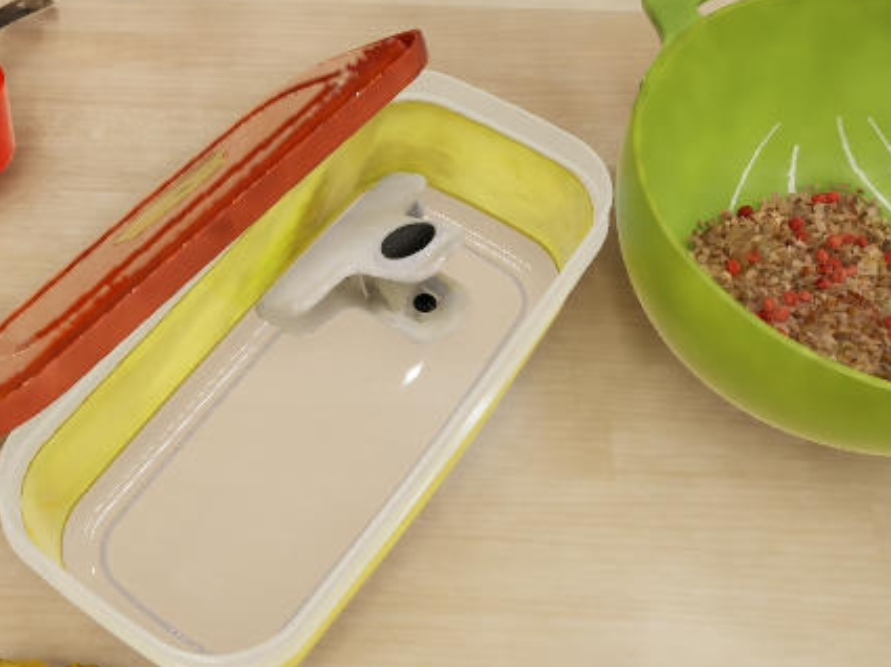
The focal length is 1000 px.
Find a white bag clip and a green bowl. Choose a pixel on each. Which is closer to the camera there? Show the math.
White bag clip: at (393, 250), depth ≈ 37.3 cm
Green bowl: at (749, 91), depth ≈ 41.4 cm
Compare the depths: 37.3 < 41.4
Answer: white bag clip
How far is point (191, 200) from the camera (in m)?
0.361
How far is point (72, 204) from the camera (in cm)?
44.9
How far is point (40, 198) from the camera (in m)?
0.451
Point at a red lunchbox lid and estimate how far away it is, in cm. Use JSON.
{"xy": [273, 152], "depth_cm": 35.1}
